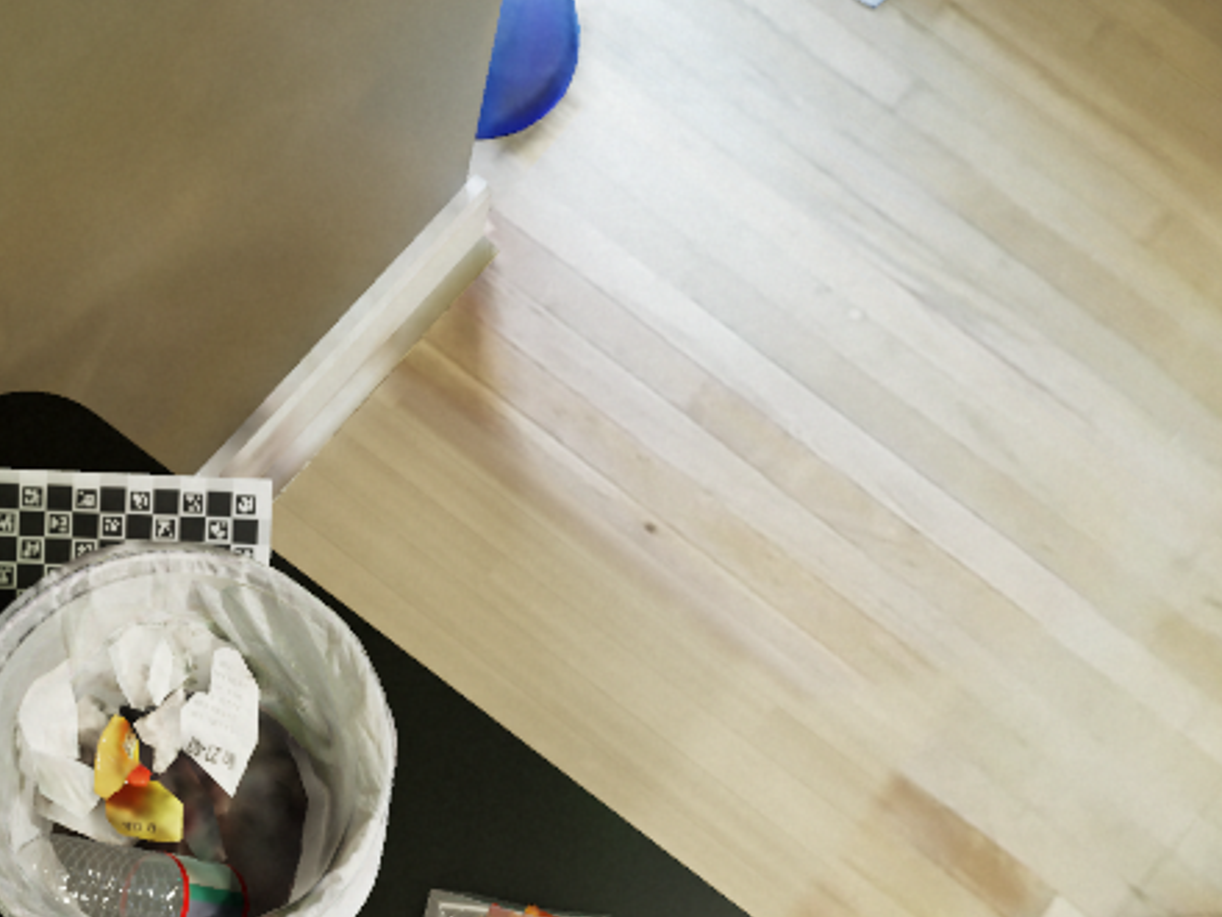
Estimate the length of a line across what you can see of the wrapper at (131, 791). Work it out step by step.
True size: about 7.6 cm
Edge pixels: (100, 744), (164, 841)
Size in pixels = sqrt((164 - 100)^2 + (841 - 744)^2) = 116 px
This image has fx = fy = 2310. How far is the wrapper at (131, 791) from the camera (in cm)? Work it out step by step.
Depth = focal length * true size / size in pixels = 2310 * 7.6 / 116 = 151.3 cm
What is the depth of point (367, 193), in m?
2.337
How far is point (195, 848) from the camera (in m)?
1.530
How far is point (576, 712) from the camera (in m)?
2.566
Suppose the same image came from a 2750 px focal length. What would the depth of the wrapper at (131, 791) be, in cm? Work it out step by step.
Depth = focal length * true size / size in pixels = 2750 * 7.6 / 116 = 180.2 cm
